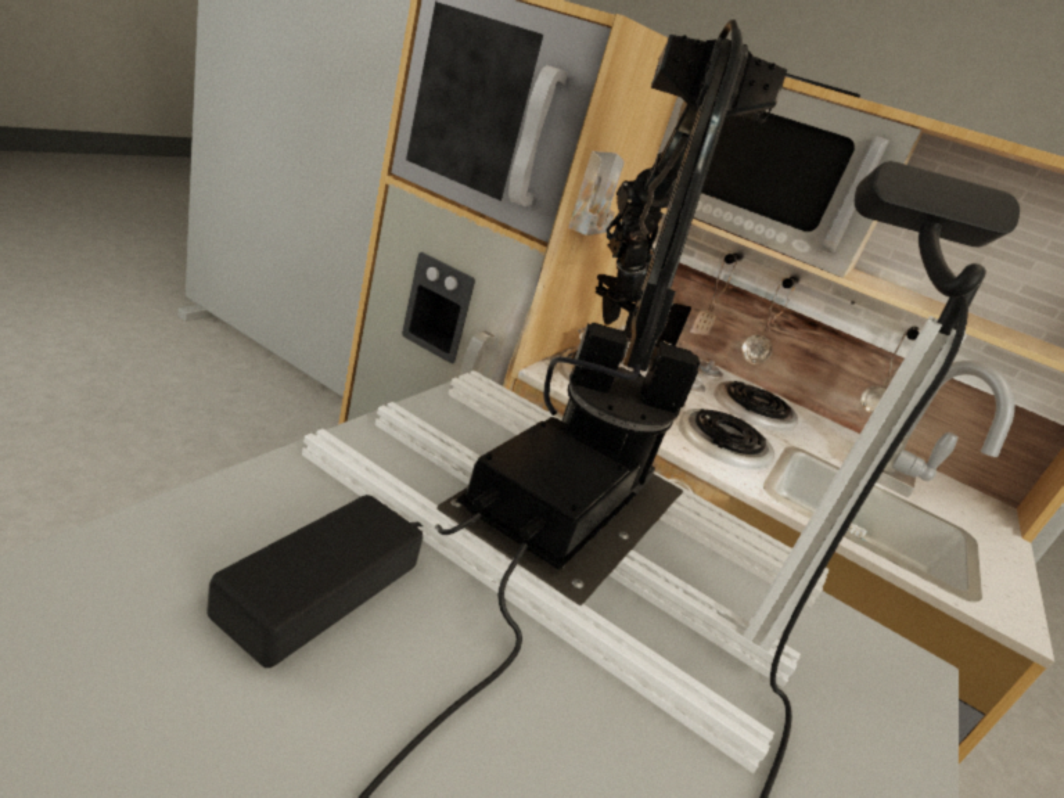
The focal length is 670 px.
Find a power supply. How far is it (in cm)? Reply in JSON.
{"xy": [302, 585], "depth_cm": 39.4}
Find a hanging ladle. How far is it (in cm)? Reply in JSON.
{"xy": [746, 352], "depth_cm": 109.6}
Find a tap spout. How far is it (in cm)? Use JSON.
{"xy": [999, 385], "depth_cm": 81.5}
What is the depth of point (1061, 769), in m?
1.419
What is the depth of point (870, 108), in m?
0.840
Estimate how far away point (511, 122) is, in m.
0.865
